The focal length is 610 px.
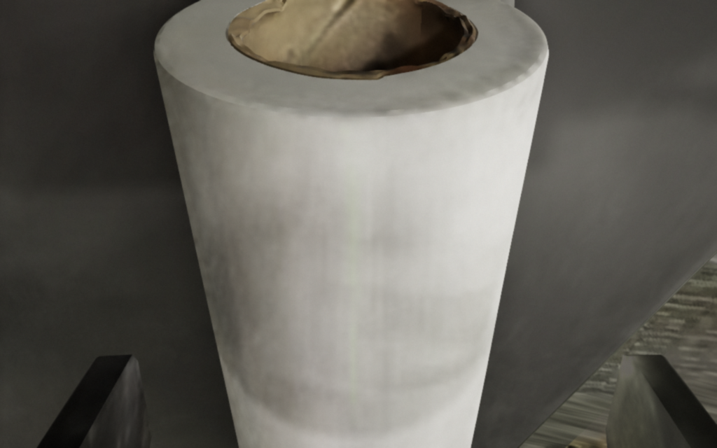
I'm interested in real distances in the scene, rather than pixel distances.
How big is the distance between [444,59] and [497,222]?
0.091 feet

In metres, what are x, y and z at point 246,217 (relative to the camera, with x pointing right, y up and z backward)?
(-0.017, 0.001, -0.091)

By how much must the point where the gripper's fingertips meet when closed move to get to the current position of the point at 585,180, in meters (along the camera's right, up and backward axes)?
(0.057, 0.038, -0.041)

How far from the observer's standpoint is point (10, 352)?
0.192m

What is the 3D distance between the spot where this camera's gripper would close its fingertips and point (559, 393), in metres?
0.125

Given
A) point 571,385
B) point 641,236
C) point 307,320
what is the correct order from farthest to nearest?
1. point 571,385
2. point 641,236
3. point 307,320

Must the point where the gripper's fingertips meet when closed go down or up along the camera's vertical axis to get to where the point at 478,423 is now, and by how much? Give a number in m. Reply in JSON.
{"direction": "down", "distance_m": 0.049}

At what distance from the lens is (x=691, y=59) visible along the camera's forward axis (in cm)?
14.3

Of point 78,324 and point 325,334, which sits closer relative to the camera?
point 325,334

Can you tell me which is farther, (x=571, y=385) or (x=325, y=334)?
(x=571, y=385)

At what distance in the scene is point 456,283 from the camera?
0.100 meters

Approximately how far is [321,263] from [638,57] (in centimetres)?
9.8

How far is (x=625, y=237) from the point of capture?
6.93 inches

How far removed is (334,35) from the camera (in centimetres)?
12.1

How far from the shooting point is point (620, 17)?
0.136 meters

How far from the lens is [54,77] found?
13.8 cm

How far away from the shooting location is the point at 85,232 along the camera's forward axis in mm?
165

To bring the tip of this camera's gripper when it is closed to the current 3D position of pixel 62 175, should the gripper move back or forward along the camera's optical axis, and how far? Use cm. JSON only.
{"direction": "forward", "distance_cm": 3.2}

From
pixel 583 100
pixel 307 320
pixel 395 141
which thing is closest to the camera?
pixel 395 141

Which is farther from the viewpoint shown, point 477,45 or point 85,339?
point 85,339

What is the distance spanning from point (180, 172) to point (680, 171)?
131mm

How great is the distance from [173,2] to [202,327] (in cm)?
10.1

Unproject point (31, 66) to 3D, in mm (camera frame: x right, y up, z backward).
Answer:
(-74, 35, -136)

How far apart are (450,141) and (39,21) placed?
10.0 centimetres

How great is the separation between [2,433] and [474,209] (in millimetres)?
207

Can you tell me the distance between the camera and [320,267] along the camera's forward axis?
0.092 meters

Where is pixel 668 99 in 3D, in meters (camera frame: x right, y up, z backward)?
(0.076, 0.031, -0.149)
